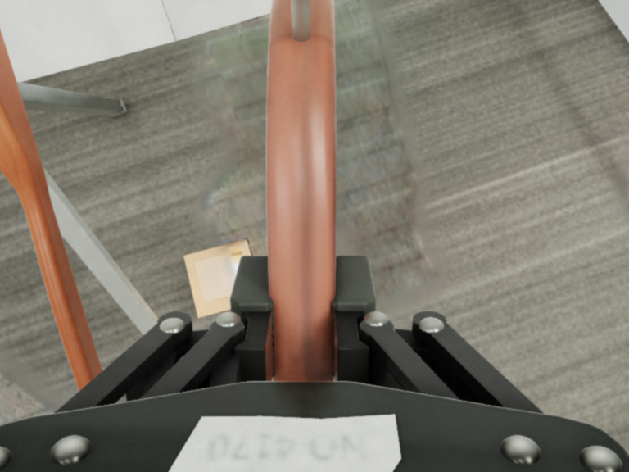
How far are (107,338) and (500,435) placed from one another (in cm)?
131.4

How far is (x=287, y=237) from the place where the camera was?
0.438ft

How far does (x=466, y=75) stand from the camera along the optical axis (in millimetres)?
1464

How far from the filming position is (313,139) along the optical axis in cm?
13.0

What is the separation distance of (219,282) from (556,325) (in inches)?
25.09

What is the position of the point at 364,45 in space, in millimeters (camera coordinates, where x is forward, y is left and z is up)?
(1483, -104, 395)

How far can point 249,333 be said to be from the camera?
131mm

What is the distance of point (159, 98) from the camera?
1456 mm

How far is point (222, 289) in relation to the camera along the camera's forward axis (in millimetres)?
1351

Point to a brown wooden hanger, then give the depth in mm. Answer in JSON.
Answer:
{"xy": [305, 48], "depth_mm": 134}

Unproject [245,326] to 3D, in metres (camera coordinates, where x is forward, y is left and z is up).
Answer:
(0.136, 0.013, -0.017)

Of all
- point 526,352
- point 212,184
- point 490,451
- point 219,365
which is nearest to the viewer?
point 490,451

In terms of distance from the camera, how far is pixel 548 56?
1473mm

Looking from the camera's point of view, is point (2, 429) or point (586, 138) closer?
point (2, 429)

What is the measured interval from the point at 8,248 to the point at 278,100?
4.524 feet

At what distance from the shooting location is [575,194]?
55.05 inches

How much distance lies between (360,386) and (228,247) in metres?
1.28

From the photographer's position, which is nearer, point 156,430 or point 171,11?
point 156,430
